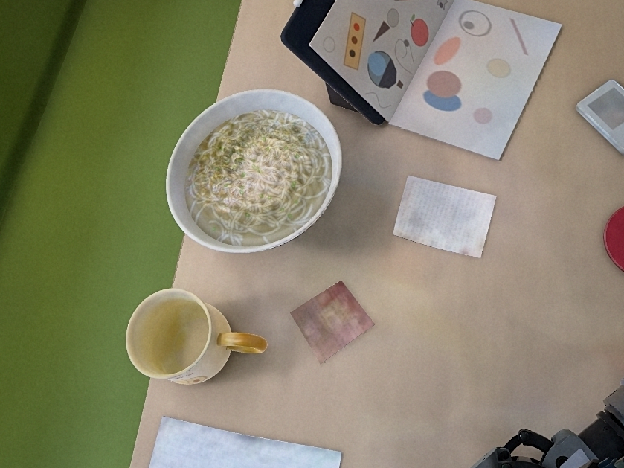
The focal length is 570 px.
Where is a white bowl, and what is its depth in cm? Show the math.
Position in the image: (280, 140)
Opposite edges: (167, 171), (341, 171)
Span in the image = 341 - 167 = 174 px
Actual span ≈ 20.3 cm
Depth = focal length · actual span / span in the image = 570 · 20.3 / 174 = 66.5 cm
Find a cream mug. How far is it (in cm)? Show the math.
Position in the image: (201, 343)
Opposite edges: (168, 380), (214, 307)
Span in the image = √((214 - 168)² + (380 - 307)²) = 86 px
Actual span ≈ 9.2 cm
Depth = focal length · actual span / span in the image = 570 · 9.2 / 86 = 61.0 cm
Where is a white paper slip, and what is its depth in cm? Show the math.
Position in the image: (463, 226)
Opposite edges: (399, 205), (488, 227)
Span in the image = √((488 - 399)² + (227 - 205)²) = 92 px
Actual span ≈ 11.0 cm
Depth = focal length · actual span / span in the image = 570 · 11.0 / 92 = 68.2 cm
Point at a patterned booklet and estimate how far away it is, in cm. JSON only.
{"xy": [417, 78], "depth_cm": 76.0}
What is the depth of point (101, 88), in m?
1.212
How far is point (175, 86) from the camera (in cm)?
118.0
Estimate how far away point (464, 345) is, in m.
0.625
